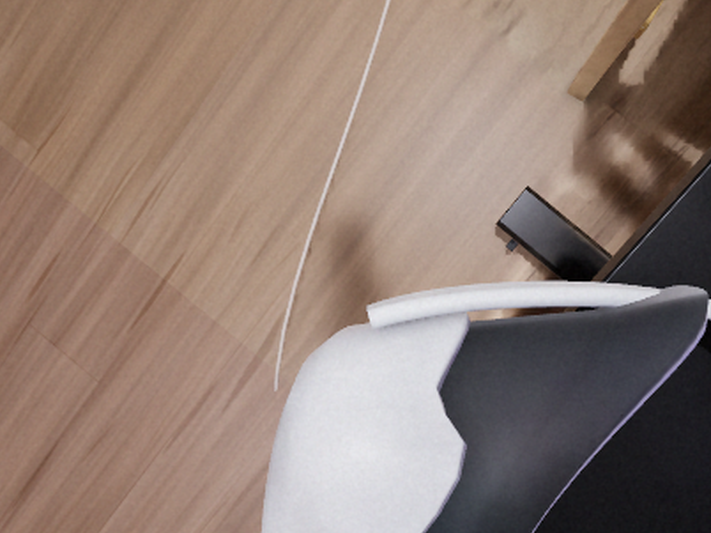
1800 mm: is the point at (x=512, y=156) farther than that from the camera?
No
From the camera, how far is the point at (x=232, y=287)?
Approx. 1008 mm
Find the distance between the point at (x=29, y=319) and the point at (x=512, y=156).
Approx. 971 mm
